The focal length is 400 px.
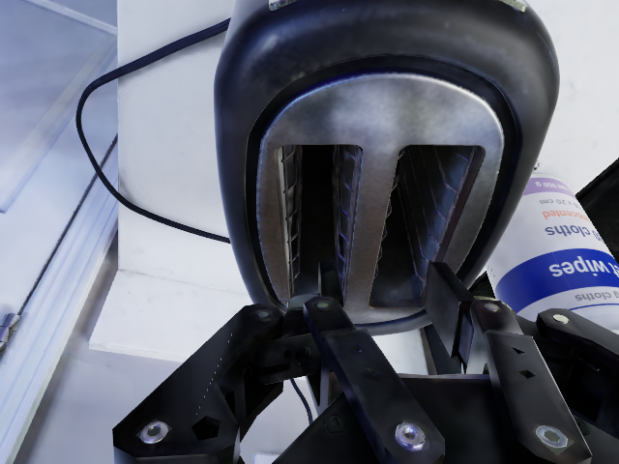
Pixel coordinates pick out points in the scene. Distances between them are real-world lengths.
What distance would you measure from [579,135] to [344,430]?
421 mm

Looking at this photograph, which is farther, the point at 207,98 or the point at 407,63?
the point at 207,98

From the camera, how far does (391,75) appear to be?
0.143m

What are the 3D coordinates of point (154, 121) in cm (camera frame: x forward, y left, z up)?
(38.0, 14.8, 10.6)

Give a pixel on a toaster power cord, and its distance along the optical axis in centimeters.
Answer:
[207,35], 30.8 centimeters

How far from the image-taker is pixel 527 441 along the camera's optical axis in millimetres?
71

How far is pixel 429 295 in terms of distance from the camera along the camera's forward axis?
0.165 m

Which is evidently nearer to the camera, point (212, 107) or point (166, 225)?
point (212, 107)

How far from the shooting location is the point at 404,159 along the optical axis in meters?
0.322

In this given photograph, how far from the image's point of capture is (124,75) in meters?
0.346

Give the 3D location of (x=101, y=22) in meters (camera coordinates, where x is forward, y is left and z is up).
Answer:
(0.949, 0.497, 0.499)

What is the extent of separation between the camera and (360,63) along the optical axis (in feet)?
0.475

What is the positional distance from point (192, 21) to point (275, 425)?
0.470 m

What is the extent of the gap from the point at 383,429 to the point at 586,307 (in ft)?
1.043

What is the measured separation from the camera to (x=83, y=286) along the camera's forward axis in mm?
531

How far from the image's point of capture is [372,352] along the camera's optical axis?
94mm

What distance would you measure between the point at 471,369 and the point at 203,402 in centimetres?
7.9

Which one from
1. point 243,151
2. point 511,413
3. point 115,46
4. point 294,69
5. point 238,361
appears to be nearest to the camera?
point 511,413
